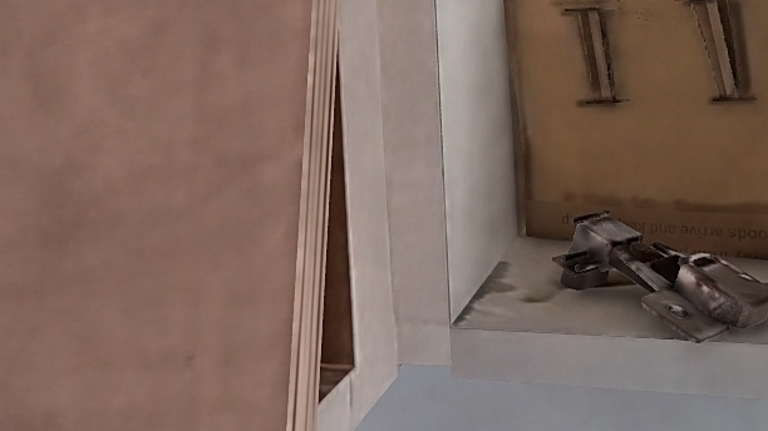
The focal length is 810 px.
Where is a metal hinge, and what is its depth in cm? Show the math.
Position in the image: (708, 285)
Edges: (572, 241), (760, 322)
Size in the image = √((760 - 572)² + (322 - 241)²) = 205 px
True size ≈ 7.7 cm
Depth = focal length × true size / size in the image = 810 × 7.7 / 205 = 30.4 cm
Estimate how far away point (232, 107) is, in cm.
19.9
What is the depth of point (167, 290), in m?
0.19
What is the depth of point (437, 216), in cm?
29.3
